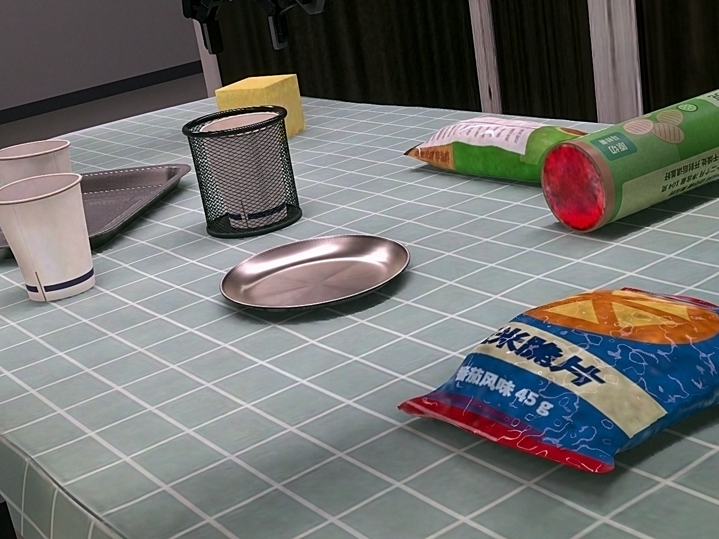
[request] Exceeds 40 mm in width: the black mesh cup at (x=220, y=223)? (yes/no)
[reply] Yes.
[request] The snack bag at (x=527, y=397) or the white paper cup at (x=58, y=263), which one's closer?
[reply] snack bag
[request] Of the two, the black mesh cup at (x=220, y=223) and the green snack tube at (x=688, y=140), which one is farther back?
[reply] black mesh cup
